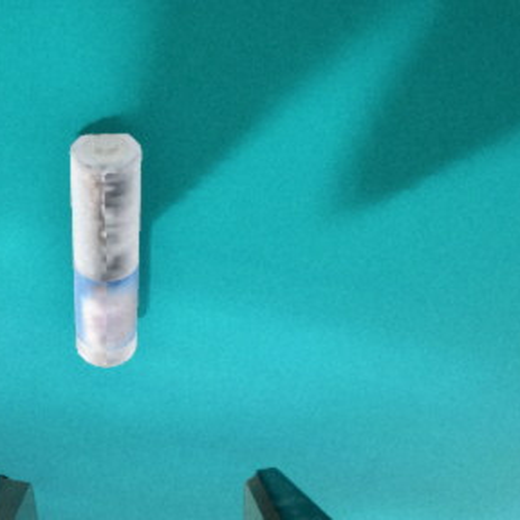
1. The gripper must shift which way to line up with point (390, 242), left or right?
right
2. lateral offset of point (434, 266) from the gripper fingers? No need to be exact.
right by 5 cm
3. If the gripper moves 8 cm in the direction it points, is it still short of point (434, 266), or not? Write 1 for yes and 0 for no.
0
